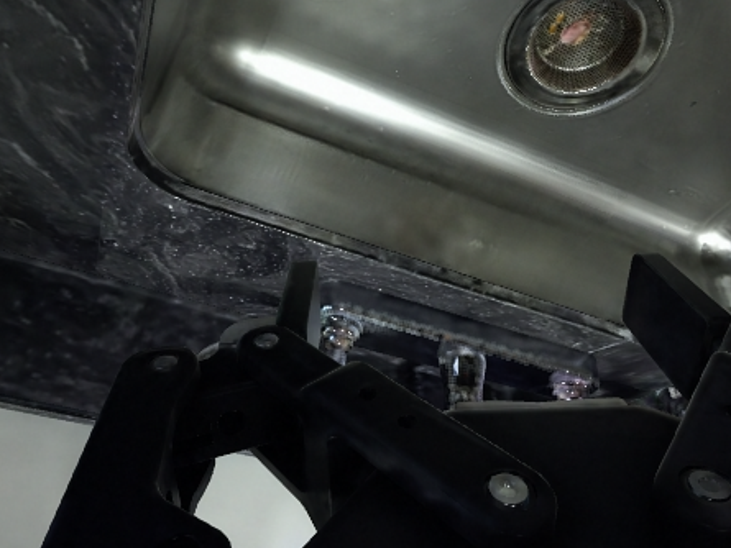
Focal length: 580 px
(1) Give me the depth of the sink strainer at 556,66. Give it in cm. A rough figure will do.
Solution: 44 cm
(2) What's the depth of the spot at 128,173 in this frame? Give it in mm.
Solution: 336 mm
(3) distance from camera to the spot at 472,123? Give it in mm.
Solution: 467 mm
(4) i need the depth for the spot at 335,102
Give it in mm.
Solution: 443 mm
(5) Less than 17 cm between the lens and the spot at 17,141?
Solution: No
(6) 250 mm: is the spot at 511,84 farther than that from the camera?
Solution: Yes
